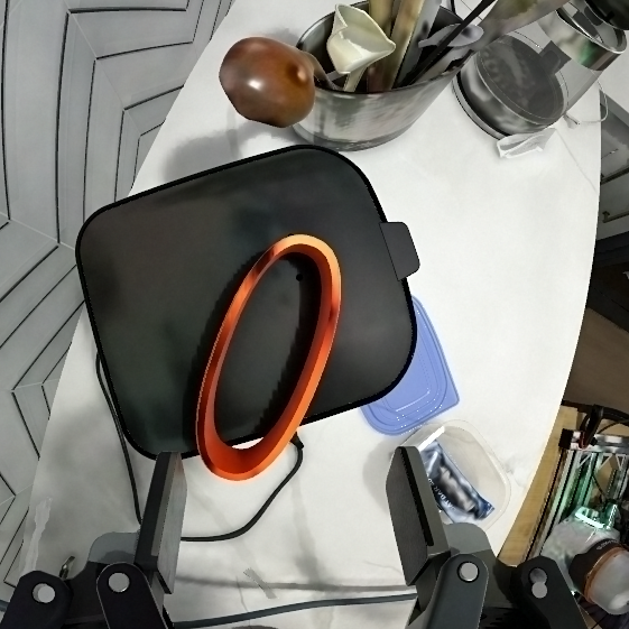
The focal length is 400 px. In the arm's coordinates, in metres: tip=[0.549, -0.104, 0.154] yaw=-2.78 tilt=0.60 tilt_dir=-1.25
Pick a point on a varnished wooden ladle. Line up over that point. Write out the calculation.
Varnished wooden ladle: at (270, 79)
Spot straight below the gripper: (276, 413)
Gap right in the image ≈ -0.001 m
Gap up in the image ≈ 0.198 m
Image right, in the arm's axes = (cos(yaw), sin(yaw)) = (cos(-2.78), sin(-2.78)) = (-0.935, -0.354)
Image up, in the arm's axes = (-sin(yaw), cos(yaw)) = (0.354, -0.935)
Move = gap right · image right + gap up · image up = -0.001 · (-0.935, -0.354) + 0.198 · (0.354, -0.935) = (0.071, -0.185) m
Target = tip + move = (0.549, -0.104) + (0.071, -0.185) = (0.620, -0.289) m
Distance to move = √(0.071² + (-0.185)²) = 0.198 m
Lined up before the move (within 0.02 m)? 0.198 ≥ 0.02, so no
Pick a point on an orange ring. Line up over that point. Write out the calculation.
Orange ring: at (269, 450)
Spot straight below the gripper: (276, 413)
Gap right in the image ≈ -0.004 m
Gap up in the image ≈ -0.011 m
Image right, in the arm's axes = (cos(yaw), sin(yaw)) = (cos(-2.78), sin(-2.78)) = (-0.935, -0.354)
Image up, in the arm's axes = (-sin(yaw), cos(yaw)) = (0.354, -0.935)
Move = gap right · image right + gap up · image up = -0.004 · (-0.935, -0.354) + (-0.011) · (0.354, -0.935) = (0.000, 0.012) m
Target = tip + move = (0.549, -0.104) + (0.000, 0.012) = (0.549, -0.092) m
Distance to move = √(0.000² + 0.012²) = 0.012 m
Lined up before the move (within 0.02 m)? 0.012 < 0.02, so yes
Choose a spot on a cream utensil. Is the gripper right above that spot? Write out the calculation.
Cream utensil: at (352, 26)
Spot straight below the gripper: (276, 413)
Gap right in the image ≈ 0.075 m
Gap up in the image ≈ 0.313 m
Image right, in the arm's axes = (cos(yaw), sin(yaw)) = (cos(-2.78), sin(-2.78)) = (-0.935, -0.354)
Image up, in the arm's axes = (-sin(yaw), cos(yaw)) = (0.354, -0.935)
Move = gap right · image right + gap up · image up = 0.075 · (-0.935, -0.354) + 0.313 · (0.354, -0.935) = (0.041, -0.319) m
Target = tip + move = (0.549, -0.104) + (0.041, -0.319) = (0.590, -0.423) m
Distance to move = √(0.041² + (-0.319)²) = 0.322 m
Lined up (within 0.02 m)? 0.322 ≥ 0.02, so no
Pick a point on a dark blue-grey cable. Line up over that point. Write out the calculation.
Dark blue-grey cable: at (257, 613)
Spot straight below the gripper: (276, 413)
Gap right in the image ≈ -0.011 m
Gap up in the image ≈ -0.248 m
Image right, in the arm's axes = (cos(yaw), sin(yaw)) = (cos(-2.78), sin(-2.78)) = (-0.935, -0.354)
Image up, in the arm's axes = (-sin(yaw), cos(yaw)) = (0.354, -0.935)
Move = gap right · image right + gap up · image up = -0.011 · (-0.935, -0.354) + (-0.248) · (0.354, -0.935) = (-0.078, 0.236) m
Target = tip + move = (0.549, -0.104) + (-0.078, 0.236) = (0.471, 0.132) m
Distance to move = √((-0.078)² + 0.236²) = 0.249 m
Lined up before the move (within 0.02 m)? 0.249 ≥ 0.02, so no
